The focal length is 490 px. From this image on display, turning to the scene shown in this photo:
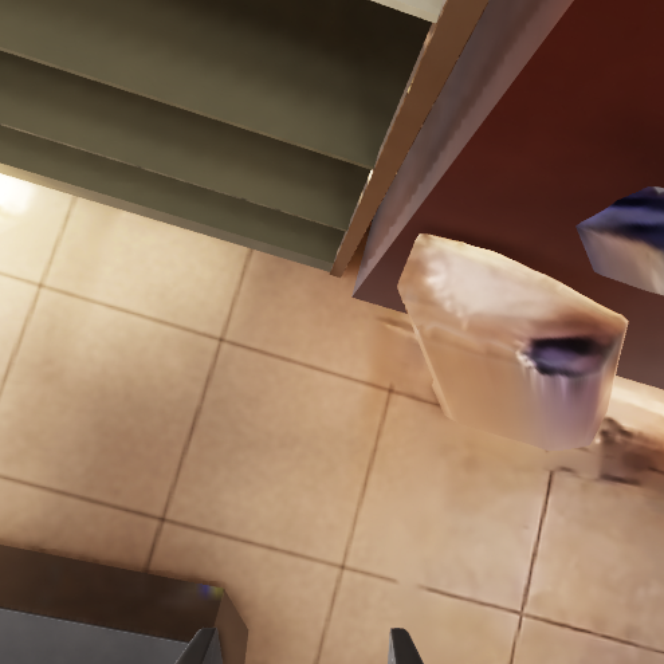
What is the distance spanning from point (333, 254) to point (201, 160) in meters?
0.302

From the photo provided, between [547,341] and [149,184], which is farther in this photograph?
[149,184]

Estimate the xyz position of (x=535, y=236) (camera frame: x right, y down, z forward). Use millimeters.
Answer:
(218, -102, 525)

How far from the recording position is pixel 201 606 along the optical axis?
79.1 cm

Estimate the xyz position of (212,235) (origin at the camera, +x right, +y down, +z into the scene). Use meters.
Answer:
(-0.235, -0.191, 0.985)

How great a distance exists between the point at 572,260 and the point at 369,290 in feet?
1.362

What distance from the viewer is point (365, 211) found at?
66.1 centimetres

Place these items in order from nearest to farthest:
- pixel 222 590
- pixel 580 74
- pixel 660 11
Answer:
pixel 660 11
pixel 580 74
pixel 222 590

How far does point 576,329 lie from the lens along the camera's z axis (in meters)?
0.544

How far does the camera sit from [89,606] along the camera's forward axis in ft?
2.331

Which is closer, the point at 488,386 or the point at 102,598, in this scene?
the point at 488,386

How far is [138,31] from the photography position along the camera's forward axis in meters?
0.544

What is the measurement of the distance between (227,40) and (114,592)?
79.8 cm

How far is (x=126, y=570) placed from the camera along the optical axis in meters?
0.864

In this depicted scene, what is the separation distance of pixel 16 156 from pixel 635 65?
98.6 centimetres

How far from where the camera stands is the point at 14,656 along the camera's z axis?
651 mm

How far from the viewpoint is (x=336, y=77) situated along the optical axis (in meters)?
0.563
